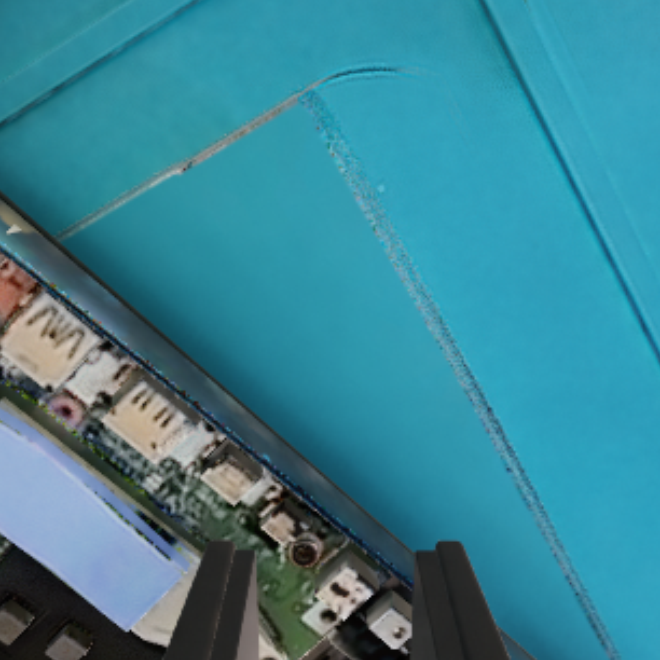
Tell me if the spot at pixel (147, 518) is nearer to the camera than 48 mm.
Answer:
No
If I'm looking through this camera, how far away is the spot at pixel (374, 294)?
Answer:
Approx. 114 mm
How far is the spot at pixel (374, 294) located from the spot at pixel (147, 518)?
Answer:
Approx. 63 mm
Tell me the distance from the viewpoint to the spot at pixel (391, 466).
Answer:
Approx. 127 mm
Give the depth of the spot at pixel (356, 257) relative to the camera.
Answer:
Approx. 111 mm
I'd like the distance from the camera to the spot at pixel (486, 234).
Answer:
Approx. 109 mm
